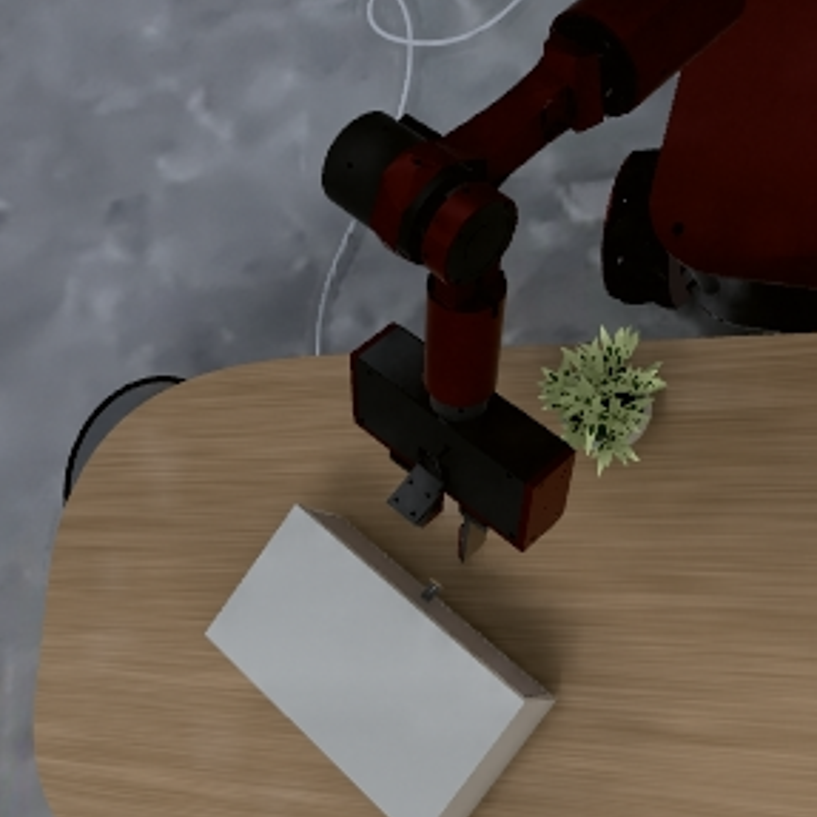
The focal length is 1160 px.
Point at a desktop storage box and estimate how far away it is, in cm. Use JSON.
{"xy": [314, 630], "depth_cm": 91.8}
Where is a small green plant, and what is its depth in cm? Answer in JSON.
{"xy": [590, 405], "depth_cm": 86.3}
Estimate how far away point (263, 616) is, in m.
0.940
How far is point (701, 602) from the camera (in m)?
0.869
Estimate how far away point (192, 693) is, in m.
1.052
